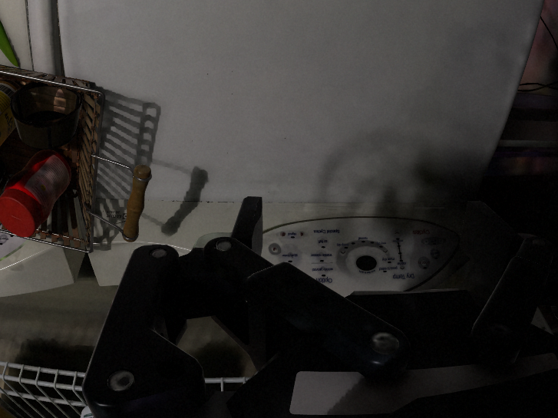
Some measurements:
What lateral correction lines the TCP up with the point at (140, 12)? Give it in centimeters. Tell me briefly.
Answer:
Best guess: 21.7 cm to the left.
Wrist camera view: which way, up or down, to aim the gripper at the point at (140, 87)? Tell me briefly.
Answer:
Move up in the image.
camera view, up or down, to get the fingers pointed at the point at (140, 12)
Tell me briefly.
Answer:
Direction: up.
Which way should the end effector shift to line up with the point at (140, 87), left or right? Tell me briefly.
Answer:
Left, judging by the image.
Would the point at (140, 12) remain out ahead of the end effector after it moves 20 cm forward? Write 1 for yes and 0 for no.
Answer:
1
